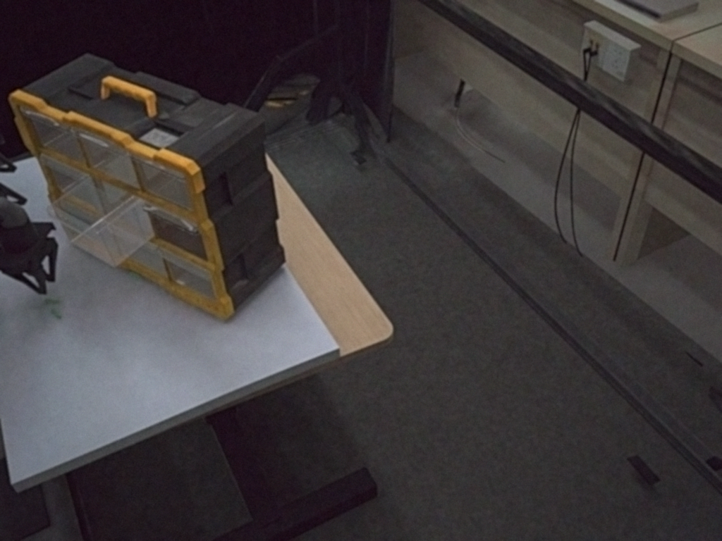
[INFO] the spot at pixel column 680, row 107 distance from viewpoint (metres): 1.70
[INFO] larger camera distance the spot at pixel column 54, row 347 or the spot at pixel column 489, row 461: spot at pixel column 489, row 461
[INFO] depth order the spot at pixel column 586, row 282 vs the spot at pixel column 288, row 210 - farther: spot at pixel column 586, row 282
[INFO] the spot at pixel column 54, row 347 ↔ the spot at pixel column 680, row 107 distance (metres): 1.44
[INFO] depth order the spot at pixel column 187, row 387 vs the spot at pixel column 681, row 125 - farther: spot at pixel column 681, row 125
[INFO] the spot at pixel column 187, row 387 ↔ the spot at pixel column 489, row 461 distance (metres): 0.83
